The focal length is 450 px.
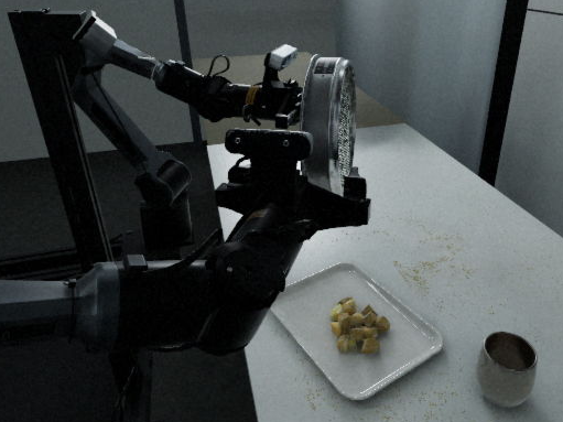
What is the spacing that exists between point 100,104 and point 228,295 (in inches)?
25.07

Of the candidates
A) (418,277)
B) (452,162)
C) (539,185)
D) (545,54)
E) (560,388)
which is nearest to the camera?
(560,388)

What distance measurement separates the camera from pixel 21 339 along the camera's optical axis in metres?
0.278

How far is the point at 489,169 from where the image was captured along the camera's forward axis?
176.7cm

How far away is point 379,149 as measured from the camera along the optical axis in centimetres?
137.9

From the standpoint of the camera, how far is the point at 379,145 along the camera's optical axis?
1402mm

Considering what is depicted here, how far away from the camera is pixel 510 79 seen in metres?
1.557

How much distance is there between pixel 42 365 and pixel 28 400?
6.3cm

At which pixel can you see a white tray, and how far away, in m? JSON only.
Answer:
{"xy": [325, 289], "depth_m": 0.833}

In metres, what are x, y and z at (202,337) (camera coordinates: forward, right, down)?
(0.337, -0.055, 0.089)

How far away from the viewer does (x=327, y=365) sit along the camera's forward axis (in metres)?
0.688

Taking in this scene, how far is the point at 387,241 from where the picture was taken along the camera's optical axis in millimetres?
953

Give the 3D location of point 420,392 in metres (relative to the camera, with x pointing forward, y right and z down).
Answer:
(0.639, 0.195, 0.251)

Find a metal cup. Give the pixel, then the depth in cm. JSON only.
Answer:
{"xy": [513, 356], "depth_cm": 62.8}

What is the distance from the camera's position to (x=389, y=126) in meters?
1.552

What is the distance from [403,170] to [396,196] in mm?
159

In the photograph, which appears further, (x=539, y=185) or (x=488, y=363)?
(x=539, y=185)

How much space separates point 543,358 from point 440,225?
0.378 m

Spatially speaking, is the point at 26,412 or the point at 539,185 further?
the point at 539,185
